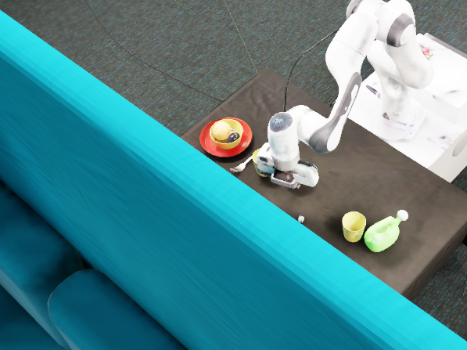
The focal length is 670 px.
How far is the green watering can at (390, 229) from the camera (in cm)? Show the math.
Actual span ≈ 15.2 cm
Edge pixels: (366, 245), (407, 218)
Span in the image = √((407 - 366)² + (245 - 218)²) = 49 px
Depth = focal length × actual span / span in the image = 670 × 15.2 / 49 = 207.8 cm
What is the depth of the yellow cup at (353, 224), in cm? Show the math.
Actual span ≈ 9.6 cm
Edge pixels: (353, 211), (353, 241)
Span in the image = 241 - 211 = 30 px
Depth = focal length × actual span / span in the image = 670 × 9.6 / 30 = 214.4 cm
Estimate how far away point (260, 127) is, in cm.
248.7
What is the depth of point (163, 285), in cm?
143.6
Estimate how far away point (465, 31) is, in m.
3.562
